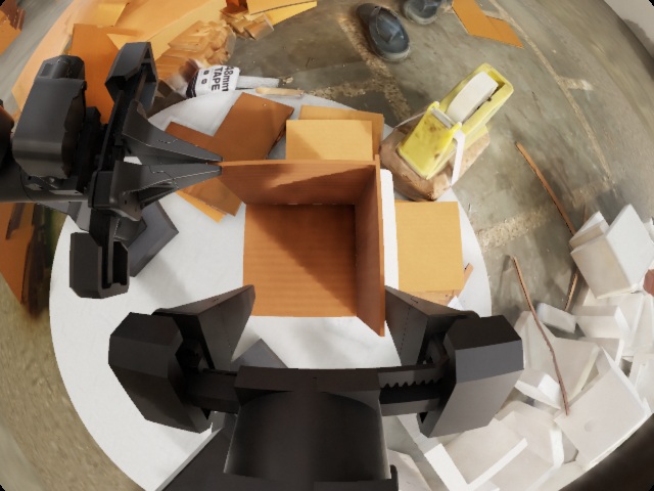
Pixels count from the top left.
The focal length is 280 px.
Between the spot at pixel (375,48) and the spot at pixel (295,330), the lens is nearest to the spot at pixel (295,330).
The estimated depth of the spot at pixel (92,161) from the camera is 0.14m.
Seen from the camera, the spot at pixel (316,273) lies at a depth of 0.29m.
The distance between the lens and the yellow tape dispenser at (436,153) is 0.38m.
The spot at pixel (159,13) has a depth from the camera of 0.36m.
In camera coordinates, the spot at pixel (100,389) has a depth of 0.43m.
The spot at pixel (404,195) sits 0.53m from the camera.
